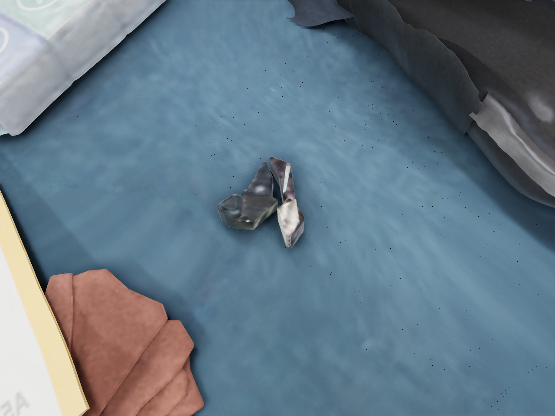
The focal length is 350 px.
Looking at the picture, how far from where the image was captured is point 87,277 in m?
0.19

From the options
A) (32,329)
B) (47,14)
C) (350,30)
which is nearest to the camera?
(32,329)

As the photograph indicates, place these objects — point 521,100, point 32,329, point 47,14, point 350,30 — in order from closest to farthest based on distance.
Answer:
point 32,329
point 521,100
point 47,14
point 350,30

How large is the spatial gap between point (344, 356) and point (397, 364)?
27mm

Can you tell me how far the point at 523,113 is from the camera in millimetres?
194

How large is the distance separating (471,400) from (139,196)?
215mm

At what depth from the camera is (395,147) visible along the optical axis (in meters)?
0.23

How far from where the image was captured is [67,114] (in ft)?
0.82

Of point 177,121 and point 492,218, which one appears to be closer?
point 492,218

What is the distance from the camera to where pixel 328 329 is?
188 mm

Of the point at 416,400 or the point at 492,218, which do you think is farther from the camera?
the point at 492,218

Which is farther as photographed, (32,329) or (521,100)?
(521,100)

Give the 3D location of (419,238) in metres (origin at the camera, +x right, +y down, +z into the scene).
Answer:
(0.083, 0.018, 0.206)

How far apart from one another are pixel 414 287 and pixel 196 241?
128 millimetres

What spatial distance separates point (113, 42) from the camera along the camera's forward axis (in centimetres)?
26.5

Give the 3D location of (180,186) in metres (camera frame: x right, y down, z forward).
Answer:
(-0.062, -0.014, 0.224)

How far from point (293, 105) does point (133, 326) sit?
17.0cm

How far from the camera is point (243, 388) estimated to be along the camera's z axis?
0.18 meters

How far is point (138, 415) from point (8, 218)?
0.13 metres

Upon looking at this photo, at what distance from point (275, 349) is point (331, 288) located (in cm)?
4.4

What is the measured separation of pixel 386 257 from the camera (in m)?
0.20

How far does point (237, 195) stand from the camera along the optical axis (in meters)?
0.20

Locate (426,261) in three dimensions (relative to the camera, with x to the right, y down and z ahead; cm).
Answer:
(8.5, 3.0, 20.1)
